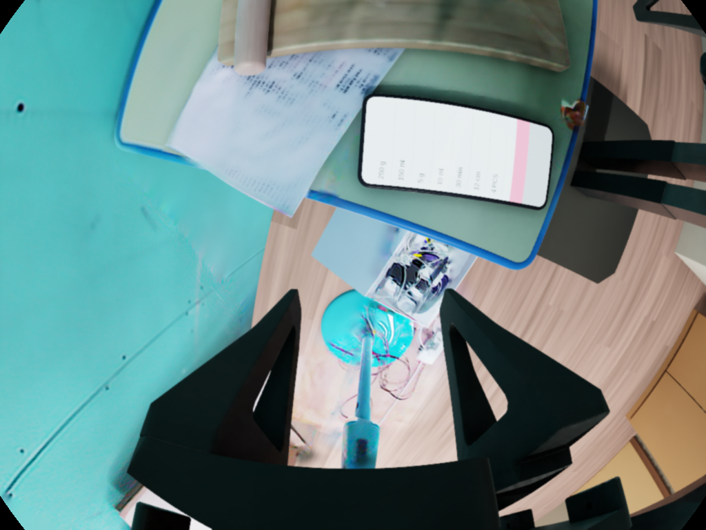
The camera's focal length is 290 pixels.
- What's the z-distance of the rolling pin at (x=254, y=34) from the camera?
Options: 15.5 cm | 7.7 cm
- 15.5 cm
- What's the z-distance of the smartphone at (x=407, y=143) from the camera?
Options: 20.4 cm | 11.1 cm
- 20.4 cm
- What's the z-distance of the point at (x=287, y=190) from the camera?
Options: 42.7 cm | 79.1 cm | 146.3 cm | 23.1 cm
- 23.1 cm
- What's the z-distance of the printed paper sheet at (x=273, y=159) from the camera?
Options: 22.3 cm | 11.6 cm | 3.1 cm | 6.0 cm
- 22.3 cm
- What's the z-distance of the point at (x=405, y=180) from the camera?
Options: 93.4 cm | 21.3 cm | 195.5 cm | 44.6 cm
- 21.3 cm
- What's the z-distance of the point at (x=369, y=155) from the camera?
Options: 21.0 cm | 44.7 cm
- 21.0 cm
